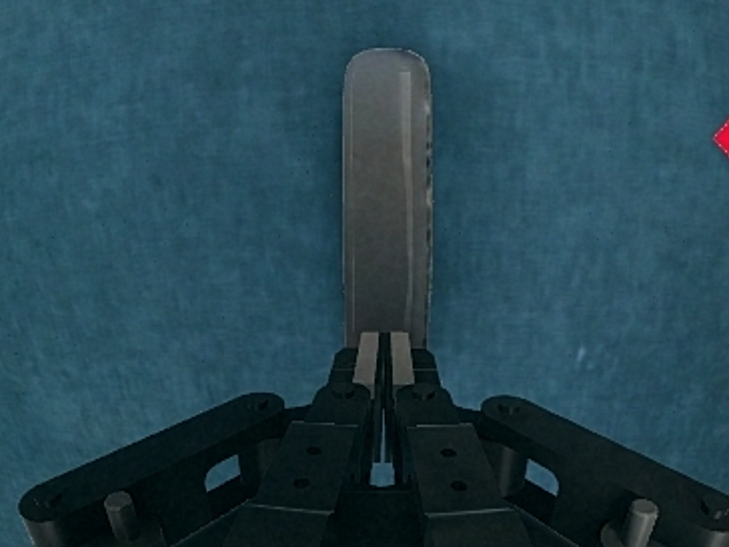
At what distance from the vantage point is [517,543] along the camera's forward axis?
0.187 feet

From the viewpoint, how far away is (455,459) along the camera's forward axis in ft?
0.262

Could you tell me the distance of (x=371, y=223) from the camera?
160 millimetres

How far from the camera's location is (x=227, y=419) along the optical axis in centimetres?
10.2

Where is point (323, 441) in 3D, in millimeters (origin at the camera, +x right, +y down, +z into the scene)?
(-7, 28, 85)

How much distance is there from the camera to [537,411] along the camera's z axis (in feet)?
0.340

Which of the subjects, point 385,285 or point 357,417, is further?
point 385,285

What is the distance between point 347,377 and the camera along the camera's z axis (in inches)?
5.20

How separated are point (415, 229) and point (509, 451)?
7.7 centimetres

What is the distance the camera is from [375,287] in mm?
163

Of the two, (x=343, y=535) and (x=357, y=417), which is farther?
(x=357, y=417)

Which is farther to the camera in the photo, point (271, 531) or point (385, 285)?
point (385, 285)

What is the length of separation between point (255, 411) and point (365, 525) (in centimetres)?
4.0

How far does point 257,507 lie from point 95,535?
0.035 m

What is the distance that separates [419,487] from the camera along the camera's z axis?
0.073 meters

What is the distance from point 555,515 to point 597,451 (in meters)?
0.015

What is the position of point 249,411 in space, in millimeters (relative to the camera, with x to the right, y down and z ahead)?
(-24, 28, 105)

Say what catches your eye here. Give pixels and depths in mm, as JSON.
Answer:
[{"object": "dark grey stapler", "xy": [389, 181], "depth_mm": 158}]
